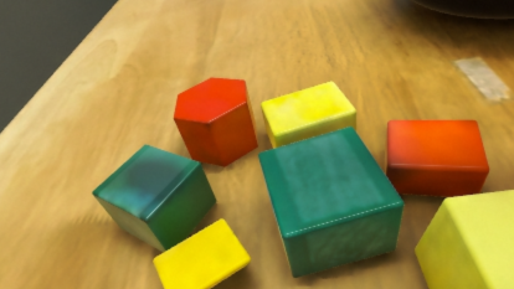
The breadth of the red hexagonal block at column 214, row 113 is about 3.7 cm.
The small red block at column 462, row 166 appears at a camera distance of 11.6 cm.
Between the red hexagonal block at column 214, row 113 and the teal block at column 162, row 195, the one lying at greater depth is the red hexagonal block.
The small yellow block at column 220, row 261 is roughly 2.8 cm across.
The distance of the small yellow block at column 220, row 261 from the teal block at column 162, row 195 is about 3.5 cm.
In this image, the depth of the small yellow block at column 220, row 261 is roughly 10.7 cm.
